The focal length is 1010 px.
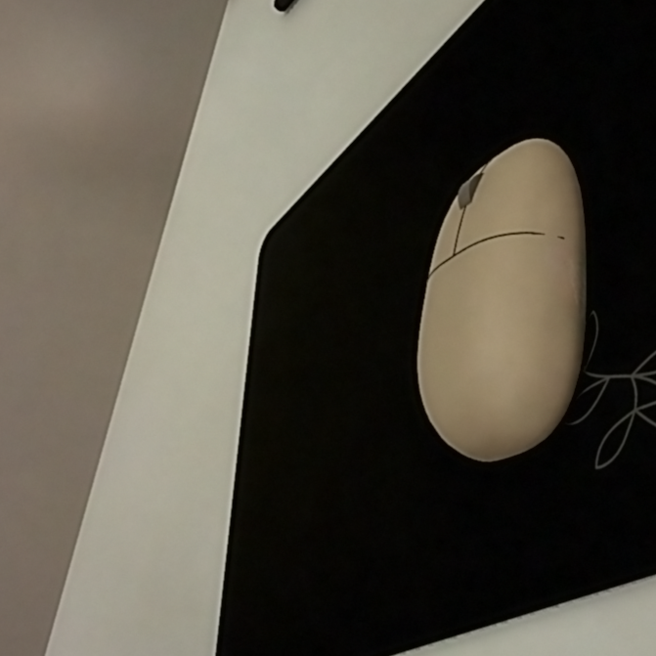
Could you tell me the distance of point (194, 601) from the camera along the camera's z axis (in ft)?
1.669

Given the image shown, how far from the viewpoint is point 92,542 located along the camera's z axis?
709 mm

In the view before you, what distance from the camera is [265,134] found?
630mm

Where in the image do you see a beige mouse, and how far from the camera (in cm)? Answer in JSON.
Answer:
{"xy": [494, 238], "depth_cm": 29.5}

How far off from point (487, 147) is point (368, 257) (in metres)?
0.085

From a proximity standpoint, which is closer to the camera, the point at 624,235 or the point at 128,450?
the point at 624,235

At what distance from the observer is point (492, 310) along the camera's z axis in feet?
0.928

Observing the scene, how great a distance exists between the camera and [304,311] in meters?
0.481

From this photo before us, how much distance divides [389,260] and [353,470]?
88 millimetres

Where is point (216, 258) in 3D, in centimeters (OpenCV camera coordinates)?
(-7.1, -4.4, 64.5)

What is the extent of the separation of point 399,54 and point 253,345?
6.53 inches

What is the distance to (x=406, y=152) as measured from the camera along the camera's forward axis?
1.418ft

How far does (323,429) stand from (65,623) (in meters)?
0.370

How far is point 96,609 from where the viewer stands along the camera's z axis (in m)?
0.653

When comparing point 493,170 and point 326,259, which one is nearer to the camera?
point 493,170

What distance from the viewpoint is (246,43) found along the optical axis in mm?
734

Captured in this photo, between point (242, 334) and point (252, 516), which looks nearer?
point (252, 516)

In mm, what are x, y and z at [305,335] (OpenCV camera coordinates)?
(-10, 4, 472)
